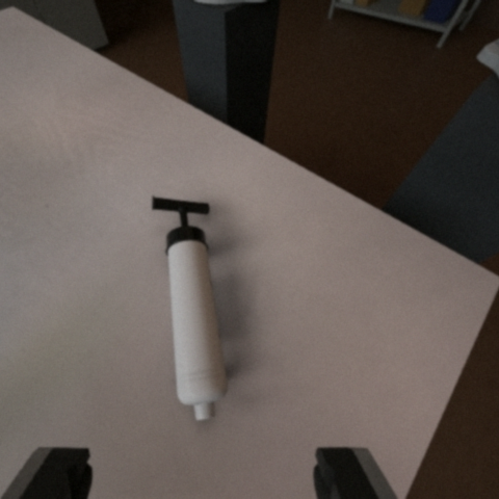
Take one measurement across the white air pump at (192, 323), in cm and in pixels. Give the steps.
Actual span ≈ 18.2 cm
Opposite edges: (180, 200), (202, 419)
Span in the image = √((202 - 180)² + (419 - 200)²) = 220 px
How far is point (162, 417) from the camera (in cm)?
17.9
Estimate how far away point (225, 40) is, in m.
0.42
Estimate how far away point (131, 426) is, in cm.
17.7
